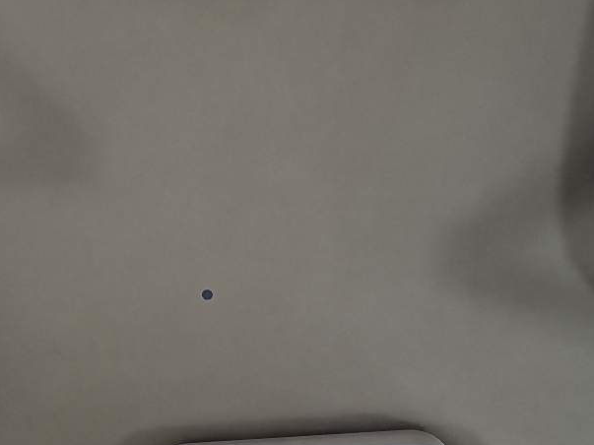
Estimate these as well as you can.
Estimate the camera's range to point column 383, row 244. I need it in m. 0.188
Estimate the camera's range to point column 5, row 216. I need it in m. 0.181
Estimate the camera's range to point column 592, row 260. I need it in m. 0.191
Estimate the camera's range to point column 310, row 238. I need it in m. 0.187
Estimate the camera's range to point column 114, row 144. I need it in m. 0.178
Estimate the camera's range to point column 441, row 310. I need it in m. 0.194
